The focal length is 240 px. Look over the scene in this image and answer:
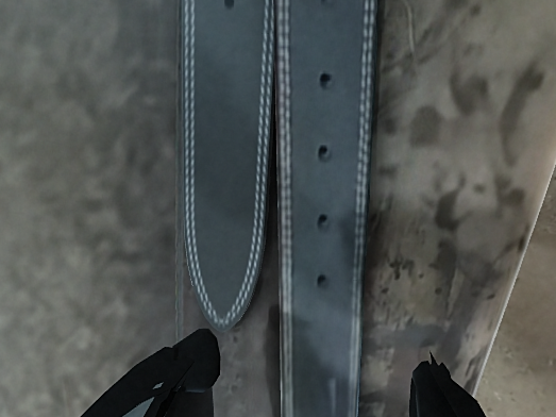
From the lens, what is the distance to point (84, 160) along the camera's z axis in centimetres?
11.0

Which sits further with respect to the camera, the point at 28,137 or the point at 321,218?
the point at 28,137

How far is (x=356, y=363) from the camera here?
110mm

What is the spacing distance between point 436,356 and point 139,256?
0.451 ft

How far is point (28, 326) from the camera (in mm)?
143

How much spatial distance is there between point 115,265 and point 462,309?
0.152 meters

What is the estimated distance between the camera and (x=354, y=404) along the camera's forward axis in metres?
0.117

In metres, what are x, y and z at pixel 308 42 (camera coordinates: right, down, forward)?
(0.011, -0.056, 0.070)

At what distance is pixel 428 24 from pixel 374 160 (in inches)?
1.98

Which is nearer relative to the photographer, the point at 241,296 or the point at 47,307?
the point at 241,296

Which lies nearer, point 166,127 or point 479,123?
point 479,123

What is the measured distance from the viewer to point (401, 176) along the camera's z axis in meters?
0.085

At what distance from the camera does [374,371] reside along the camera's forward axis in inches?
4.53

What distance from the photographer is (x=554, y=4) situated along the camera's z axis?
0.188 ft

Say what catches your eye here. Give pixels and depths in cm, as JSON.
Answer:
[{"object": "dark grey leather strip", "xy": [323, 272], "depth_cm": 9.8}]

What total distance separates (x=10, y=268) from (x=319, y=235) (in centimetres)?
14.2

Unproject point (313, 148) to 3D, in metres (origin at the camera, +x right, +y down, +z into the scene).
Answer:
(0.014, -0.023, 0.082)

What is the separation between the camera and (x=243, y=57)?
0.078 m
